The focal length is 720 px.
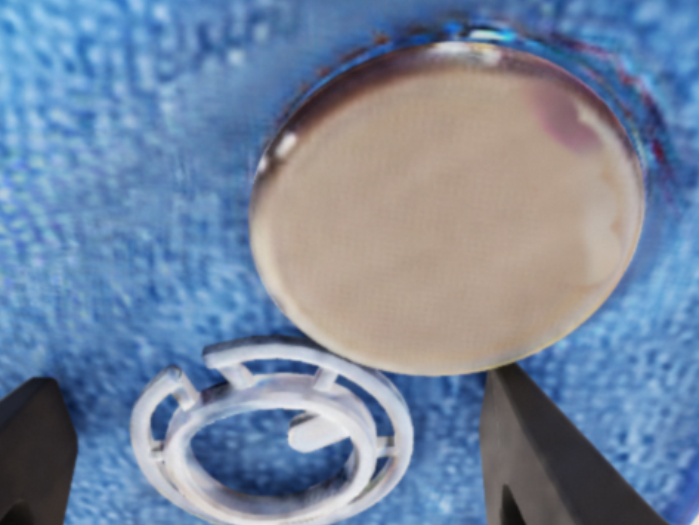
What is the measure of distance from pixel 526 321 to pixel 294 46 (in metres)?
0.039

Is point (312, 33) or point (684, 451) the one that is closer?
point (312, 33)

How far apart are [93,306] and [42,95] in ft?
0.091

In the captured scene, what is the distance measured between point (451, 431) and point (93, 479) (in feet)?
0.176

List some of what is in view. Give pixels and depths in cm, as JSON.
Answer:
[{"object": "plastic movement ring", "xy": [201, 497], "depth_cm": 10.1}]

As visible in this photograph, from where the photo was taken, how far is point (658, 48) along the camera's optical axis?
0.064 m

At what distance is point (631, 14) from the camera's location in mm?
63

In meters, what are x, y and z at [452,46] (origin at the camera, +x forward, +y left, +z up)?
(0.063, -0.009, 0.019)

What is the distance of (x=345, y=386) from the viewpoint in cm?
9.4

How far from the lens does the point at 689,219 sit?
76 millimetres

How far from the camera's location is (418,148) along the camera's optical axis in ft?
0.222

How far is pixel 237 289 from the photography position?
0.272ft

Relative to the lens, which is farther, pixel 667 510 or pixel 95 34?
pixel 667 510

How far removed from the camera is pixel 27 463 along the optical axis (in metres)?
0.084

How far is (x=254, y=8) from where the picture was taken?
62mm

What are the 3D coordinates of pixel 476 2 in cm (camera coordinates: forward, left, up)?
(6.3, -1.1, 2.3)

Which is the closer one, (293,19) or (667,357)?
(293,19)
